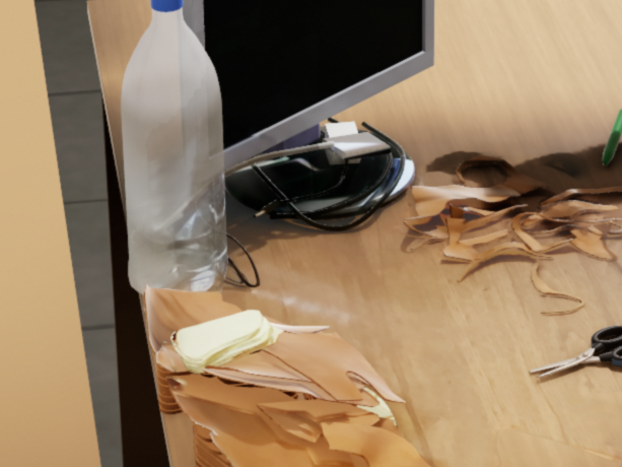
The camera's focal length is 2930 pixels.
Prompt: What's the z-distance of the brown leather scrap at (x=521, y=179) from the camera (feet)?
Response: 10.2

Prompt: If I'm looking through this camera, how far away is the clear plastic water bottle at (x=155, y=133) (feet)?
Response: 9.2

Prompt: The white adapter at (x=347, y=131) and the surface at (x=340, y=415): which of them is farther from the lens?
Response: white adapter at (x=347, y=131)

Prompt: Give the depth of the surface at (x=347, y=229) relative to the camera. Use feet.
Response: 10.0

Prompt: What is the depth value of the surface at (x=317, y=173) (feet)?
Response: 10.2

